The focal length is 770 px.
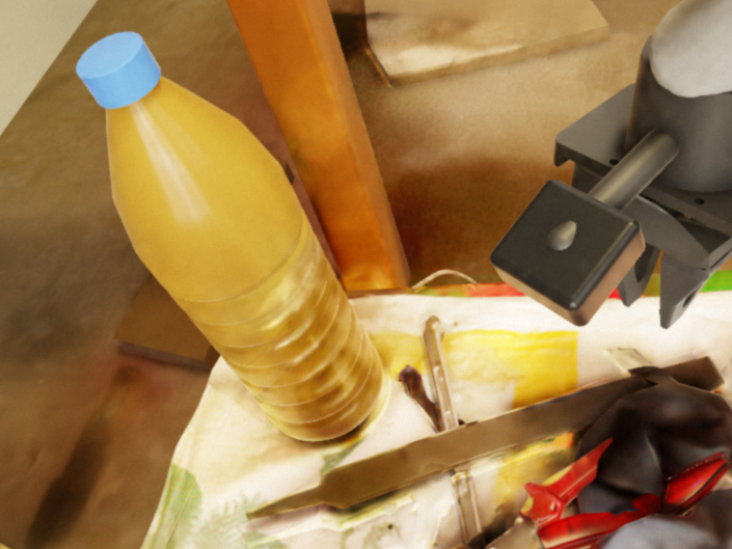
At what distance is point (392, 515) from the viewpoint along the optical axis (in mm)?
462

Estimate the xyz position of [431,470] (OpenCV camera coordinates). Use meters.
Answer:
(0.039, 0.118, 0.460)

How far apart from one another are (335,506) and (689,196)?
0.284m

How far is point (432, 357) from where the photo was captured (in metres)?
0.516

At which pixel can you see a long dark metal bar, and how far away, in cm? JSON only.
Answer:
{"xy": [600, 399], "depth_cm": 46.2}

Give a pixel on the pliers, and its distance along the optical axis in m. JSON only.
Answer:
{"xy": [548, 531], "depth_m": 0.413}

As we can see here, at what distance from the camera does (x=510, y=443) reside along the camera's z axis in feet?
1.502

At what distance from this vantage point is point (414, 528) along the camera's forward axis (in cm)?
45.3

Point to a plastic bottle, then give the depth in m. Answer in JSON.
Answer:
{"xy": [252, 258], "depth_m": 0.371}

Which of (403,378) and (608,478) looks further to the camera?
(403,378)

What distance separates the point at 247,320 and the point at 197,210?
0.246ft

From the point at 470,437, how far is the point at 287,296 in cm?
15.3

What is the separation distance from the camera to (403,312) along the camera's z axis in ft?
1.827

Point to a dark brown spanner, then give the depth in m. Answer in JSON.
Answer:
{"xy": [424, 404], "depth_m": 0.500}

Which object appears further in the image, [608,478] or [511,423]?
[511,423]

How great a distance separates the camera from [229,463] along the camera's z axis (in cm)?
52.0

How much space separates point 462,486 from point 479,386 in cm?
7.1

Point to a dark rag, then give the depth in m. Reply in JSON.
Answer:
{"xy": [662, 426], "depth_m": 0.429}

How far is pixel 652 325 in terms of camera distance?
0.493 metres

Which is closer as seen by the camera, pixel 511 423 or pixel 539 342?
pixel 511 423

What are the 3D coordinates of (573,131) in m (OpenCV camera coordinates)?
(0.094, -0.065, 0.350)

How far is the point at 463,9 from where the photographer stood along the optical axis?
4.264ft
